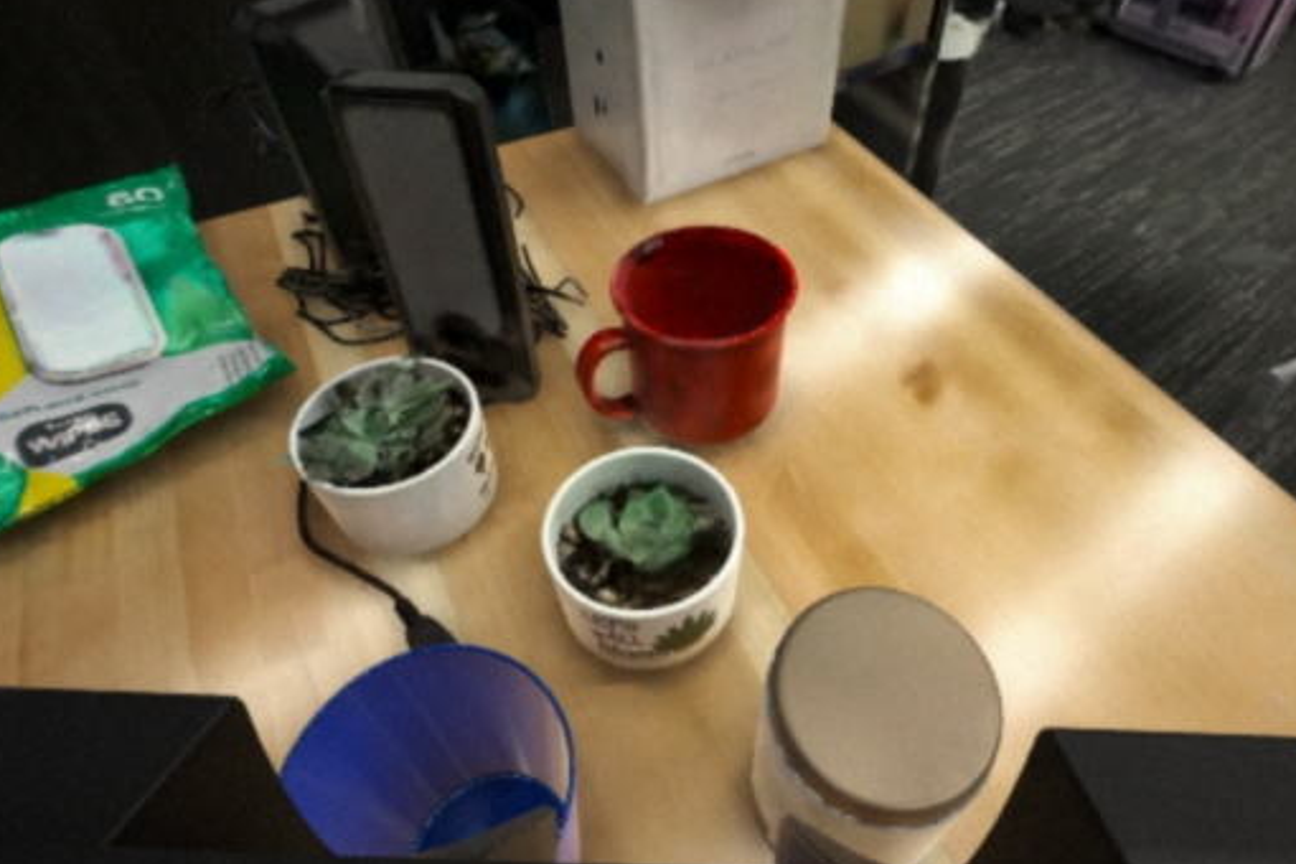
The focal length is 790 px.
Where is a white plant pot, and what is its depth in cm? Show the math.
Position in the image: (644, 600)
Edges: (642, 447), (642, 668)
Size in the image = 668 - 447 = 221 px
Physical size: about 9.2 cm
Depth = focal length * physical size / size in the image = 790 * 9.2 / 221 = 32.9 cm
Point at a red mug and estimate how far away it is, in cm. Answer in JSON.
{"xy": [684, 351], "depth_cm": 35.7}
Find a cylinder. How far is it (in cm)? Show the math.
Position in the image: (908, 733)
Edges: (762, 706), (998, 750)
Size in the image = sqrt((998 - 762)^2 + (750 - 706)^2) = 240 px
Physical size: about 6.7 cm
Depth = focal length * physical size / size in the image = 790 * 6.7 / 240 = 22.1 cm
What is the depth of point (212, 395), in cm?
39.9
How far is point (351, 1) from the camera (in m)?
0.38
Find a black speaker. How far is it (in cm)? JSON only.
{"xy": [445, 219], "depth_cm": 35.0}
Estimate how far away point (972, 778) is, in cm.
21.5
